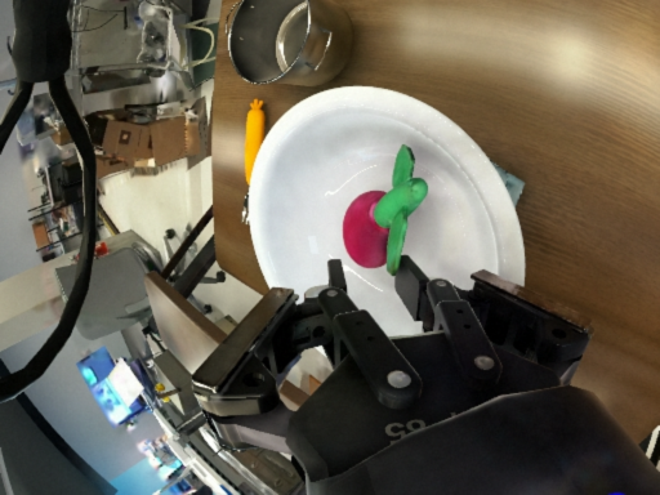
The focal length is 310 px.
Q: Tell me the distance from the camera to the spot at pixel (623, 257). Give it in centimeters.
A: 15.8 centimeters
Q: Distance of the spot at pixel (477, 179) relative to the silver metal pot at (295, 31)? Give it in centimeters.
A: 24.6 centimeters
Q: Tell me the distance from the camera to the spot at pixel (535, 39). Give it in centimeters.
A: 14.9 centimeters
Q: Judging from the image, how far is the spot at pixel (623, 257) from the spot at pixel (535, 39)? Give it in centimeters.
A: 17.1 centimeters
